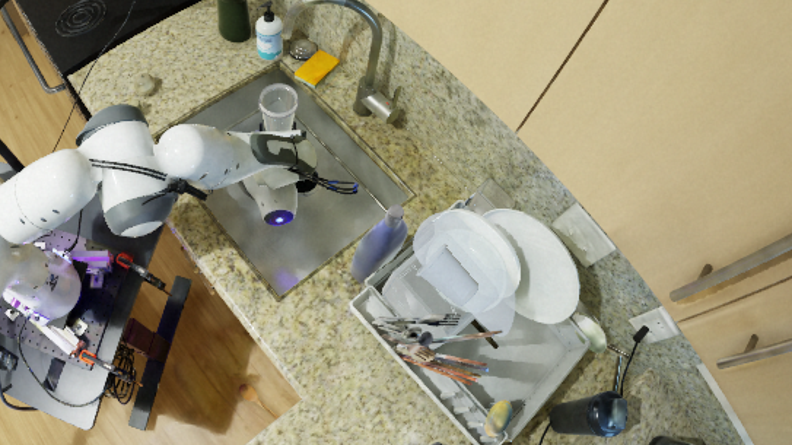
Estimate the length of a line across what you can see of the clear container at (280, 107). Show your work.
True size ≈ 9.5 cm
Opposite edges: (259, 107), (297, 107)
Size in pixels = 297 − 259 = 38 px
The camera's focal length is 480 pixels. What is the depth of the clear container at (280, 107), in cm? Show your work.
Depth = focal length × true size / size in pixels = 480 × 9.5 / 38 = 120.0 cm
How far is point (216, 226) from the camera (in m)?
1.048
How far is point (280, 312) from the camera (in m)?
1.001
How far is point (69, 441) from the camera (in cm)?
163.4
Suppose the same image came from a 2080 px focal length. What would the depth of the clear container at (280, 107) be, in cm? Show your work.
Depth = focal length × true size / size in pixels = 2080 × 9.5 / 38 = 520.0 cm
